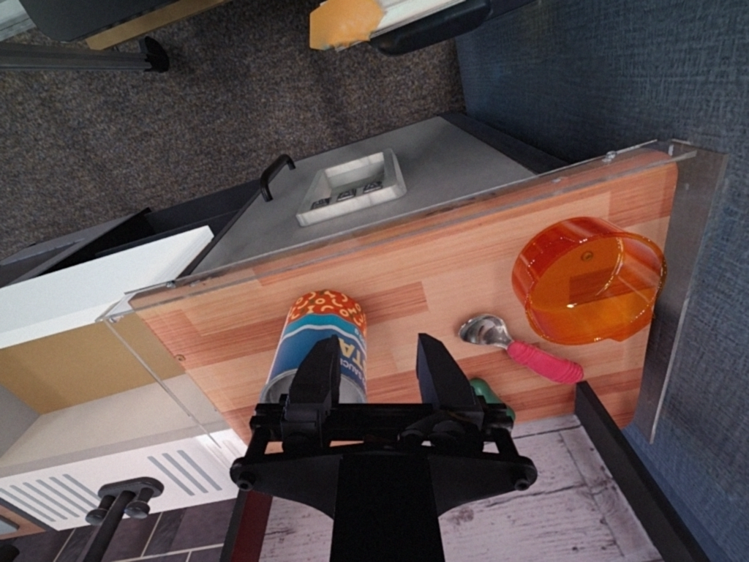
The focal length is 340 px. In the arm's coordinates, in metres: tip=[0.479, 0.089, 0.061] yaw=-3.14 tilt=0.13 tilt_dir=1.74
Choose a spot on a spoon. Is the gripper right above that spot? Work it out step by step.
Spoon: at (537, 363)
Going straight down, the gripper lands at: (376, 266)
Error right in the picture ≈ 0.133 m
Error up in the picture ≈ -0.083 m
Picture right, in the arm's axes = (cos(yaw), sin(yaw)) = (cos(-3.14), sin(-3.14)) = (-1.000, -0.002)
Picture up, in the arm's axes = (-sin(yaw), cos(yaw)) = (0.002, -1.000)
Move = error right · picture right + error up · picture up = 0.133 · (-1.000, -0.002) + (-0.083) · (0.002, -1.000) = (-0.133, 0.083) m
Target = tip + move = (0.479, 0.089) + (-0.133, 0.083) = (0.346, 0.172) m
Length of the move = √((-0.133)² + 0.083²) = 0.157 m
Lined up (within 0.02 m)? 0.157 ≥ 0.02, so no
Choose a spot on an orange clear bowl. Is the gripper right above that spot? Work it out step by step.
Orange clear bowl: at (574, 281)
Going straight down, the gripper lands at: (376, 266)
Error right in the picture ≈ 0.148 m
Error up in the picture ≈ -0.012 m
Picture right, in the arm's axes = (cos(yaw), sin(yaw)) = (cos(-3.14), sin(-3.14)) = (-1.000, -0.002)
Picture up, in the arm's axes = (-sin(yaw), cos(yaw)) = (0.002, -1.000)
Move = error right · picture right + error up · picture up = 0.148 · (-1.000, -0.002) + (-0.012) · (0.002, -1.000) = (-0.148, 0.012) m
Target = tip + move = (0.479, 0.089) + (-0.148, 0.012) = (0.331, 0.101) m
Length of the move = √((-0.148)² + 0.012²) = 0.148 m
Lined up (within 0.02 m)? 0.148 ≥ 0.02, so no
